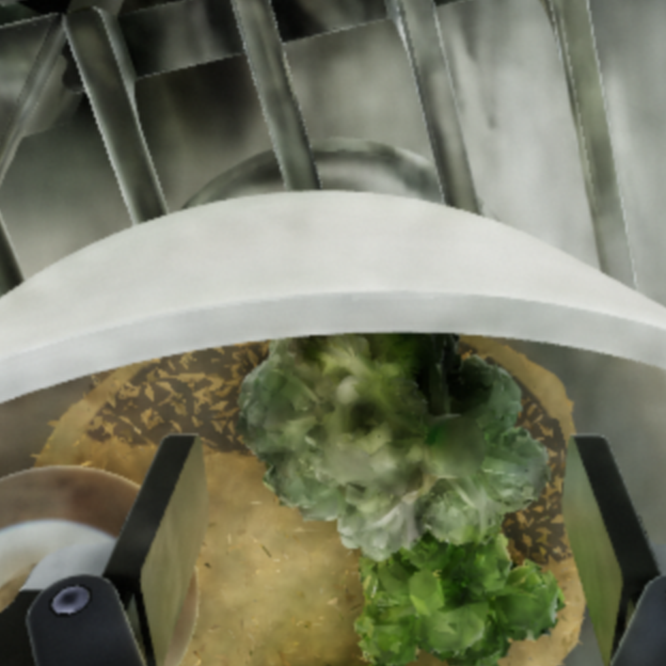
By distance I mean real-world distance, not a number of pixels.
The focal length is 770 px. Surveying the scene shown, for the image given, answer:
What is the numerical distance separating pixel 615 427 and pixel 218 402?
0.097m

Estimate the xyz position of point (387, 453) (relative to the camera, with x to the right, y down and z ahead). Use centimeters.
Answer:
(1.1, 2.3, 15.2)

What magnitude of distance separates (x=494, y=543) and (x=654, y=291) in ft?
0.402

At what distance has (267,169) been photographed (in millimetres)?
232

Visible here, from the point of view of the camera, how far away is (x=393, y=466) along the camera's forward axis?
6.01 inches

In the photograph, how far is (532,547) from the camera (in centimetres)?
20.3

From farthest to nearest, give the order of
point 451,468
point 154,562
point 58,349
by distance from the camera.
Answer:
point 451,468 → point 154,562 → point 58,349

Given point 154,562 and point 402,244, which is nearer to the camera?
point 402,244

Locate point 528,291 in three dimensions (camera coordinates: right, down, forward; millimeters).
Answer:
(19, -4, 75)

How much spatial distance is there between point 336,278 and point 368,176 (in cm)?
16.3

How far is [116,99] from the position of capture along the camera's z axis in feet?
0.555

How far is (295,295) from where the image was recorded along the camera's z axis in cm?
6.9

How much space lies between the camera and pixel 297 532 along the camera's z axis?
0.193 meters

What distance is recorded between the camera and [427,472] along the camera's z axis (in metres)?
0.156

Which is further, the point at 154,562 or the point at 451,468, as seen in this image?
the point at 451,468

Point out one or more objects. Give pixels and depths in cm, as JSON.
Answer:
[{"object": "green vegetable", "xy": [381, 395], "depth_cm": 15.4}]

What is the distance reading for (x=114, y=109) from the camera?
0.557 ft

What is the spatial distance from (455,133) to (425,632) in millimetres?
115
